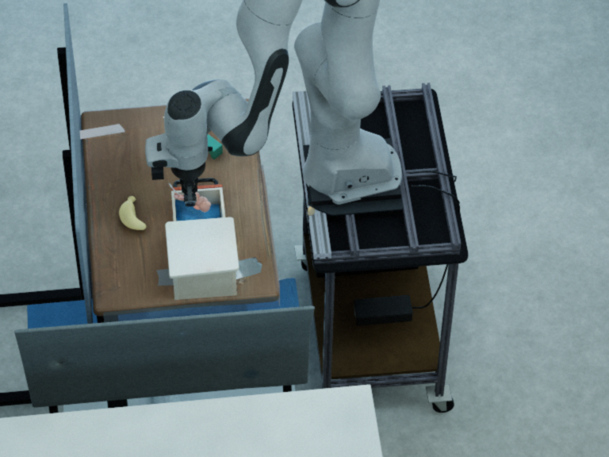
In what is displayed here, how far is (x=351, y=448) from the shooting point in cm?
388.0

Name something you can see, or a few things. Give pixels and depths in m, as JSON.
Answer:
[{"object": "yellow toy banana", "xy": [125, 209], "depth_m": 4.303}]

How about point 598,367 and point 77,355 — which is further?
point 598,367

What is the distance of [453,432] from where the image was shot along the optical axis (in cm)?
476.3

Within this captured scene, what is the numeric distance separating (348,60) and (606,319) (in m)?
1.328

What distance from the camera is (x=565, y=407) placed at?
4.814 meters

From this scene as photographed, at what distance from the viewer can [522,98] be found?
548.0cm

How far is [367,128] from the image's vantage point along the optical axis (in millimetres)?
4542

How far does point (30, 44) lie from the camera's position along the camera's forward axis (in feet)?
18.370

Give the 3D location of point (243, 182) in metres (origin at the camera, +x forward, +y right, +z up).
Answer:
(4.395, -0.138, 0.106)

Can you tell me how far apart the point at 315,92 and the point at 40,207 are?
1.299 m

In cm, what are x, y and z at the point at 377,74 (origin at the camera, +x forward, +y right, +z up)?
(553.4, 21.1, 44.1)

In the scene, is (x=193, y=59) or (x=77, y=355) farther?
(x=193, y=59)

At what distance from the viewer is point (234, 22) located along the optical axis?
566.3cm

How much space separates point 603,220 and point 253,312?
5.020ft

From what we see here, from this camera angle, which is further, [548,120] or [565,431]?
[548,120]

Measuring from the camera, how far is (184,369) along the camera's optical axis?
13.877 feet

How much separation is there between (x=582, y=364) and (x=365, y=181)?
921 millimetres
